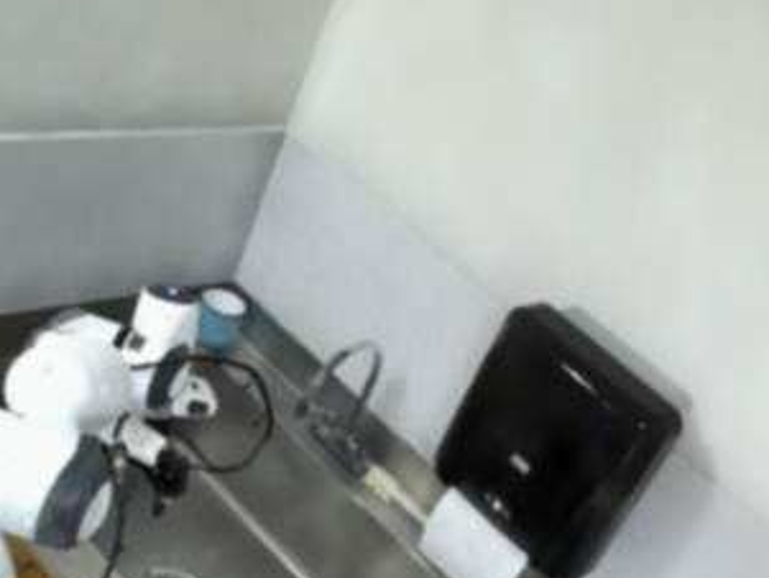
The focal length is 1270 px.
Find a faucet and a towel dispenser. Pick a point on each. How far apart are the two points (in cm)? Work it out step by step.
Faucet: at (338, 443), depth: about 253.7 cm
Towel dispenser: at (565, 482), depth: about 205.0 cm
Gap across the image: about 41.2 cm
Depth gap = 253.7 - 205.0 = 48.7 cm
Distance = sqrt(gap across the image^2 + depth gap^2) = sqrt(41.2^2 + 48.7^2) = 63.8 cm
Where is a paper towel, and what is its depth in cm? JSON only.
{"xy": [479, 558], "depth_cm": 218.7}
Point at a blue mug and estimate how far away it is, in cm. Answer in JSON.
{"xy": [218, 323], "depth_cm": 264.0}
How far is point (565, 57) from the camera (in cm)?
213.1
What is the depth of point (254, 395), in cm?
260.4
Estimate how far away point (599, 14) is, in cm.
207.7
